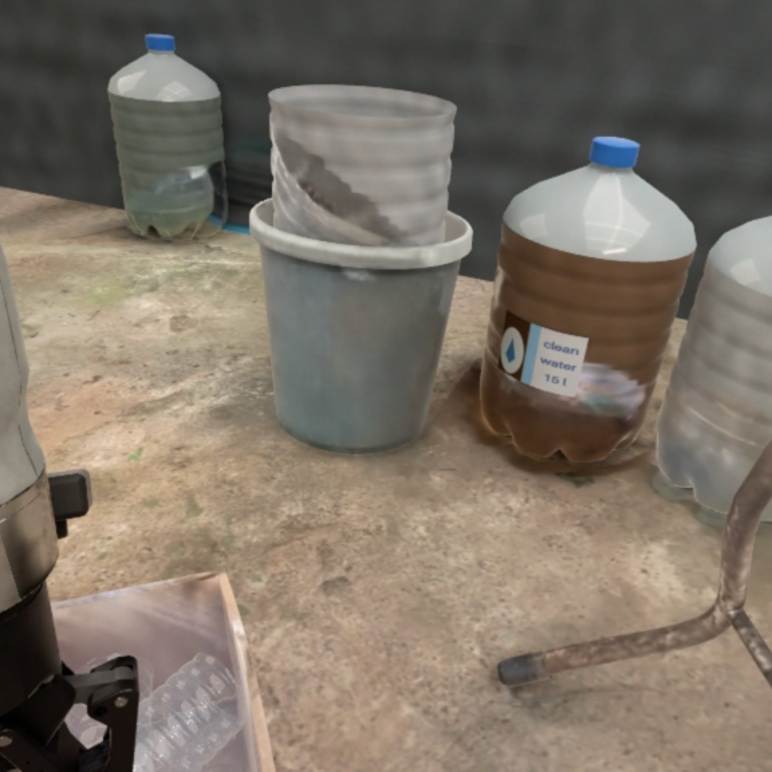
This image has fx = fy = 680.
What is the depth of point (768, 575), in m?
0.85
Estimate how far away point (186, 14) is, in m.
1.54
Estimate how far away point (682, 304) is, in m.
1.49
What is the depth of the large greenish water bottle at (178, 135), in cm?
150.6
